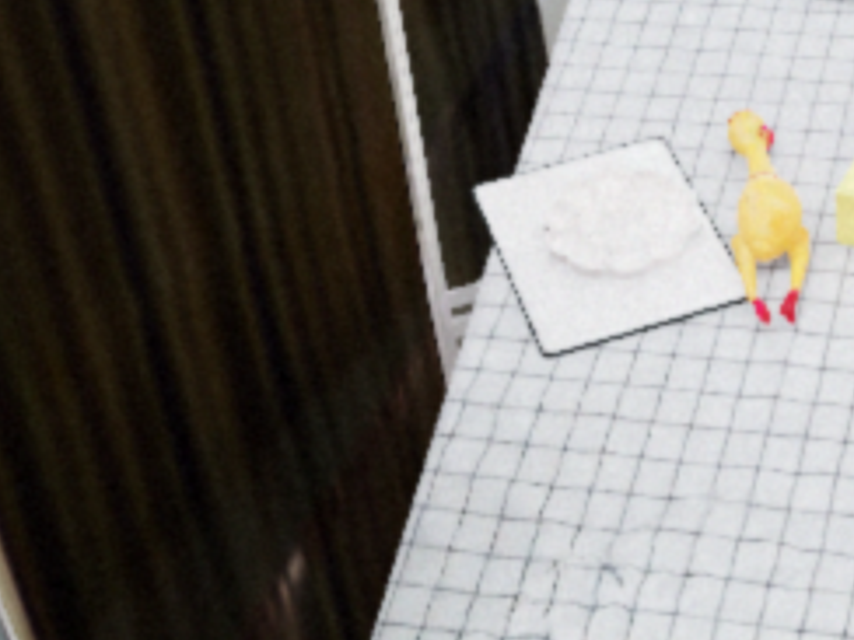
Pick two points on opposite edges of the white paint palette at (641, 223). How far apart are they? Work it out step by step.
Physical size ≈ 17.7 cm
Endpoints: (543, 223), (703, 223)
Size in the image = 703 − 543 = 160 px
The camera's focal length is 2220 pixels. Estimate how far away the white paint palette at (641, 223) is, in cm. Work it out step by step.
Distance = focal length × physical size / size in the image = 2220 × 17.7 / 160 = 245.6 cm
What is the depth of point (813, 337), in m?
2.277
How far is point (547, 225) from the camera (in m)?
2.431
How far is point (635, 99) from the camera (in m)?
2.627
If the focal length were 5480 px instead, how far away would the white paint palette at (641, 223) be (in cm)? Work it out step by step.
Distance = focal length × physical size / size in the image = 5480 × 17.7 / 160 = 606.2 cm
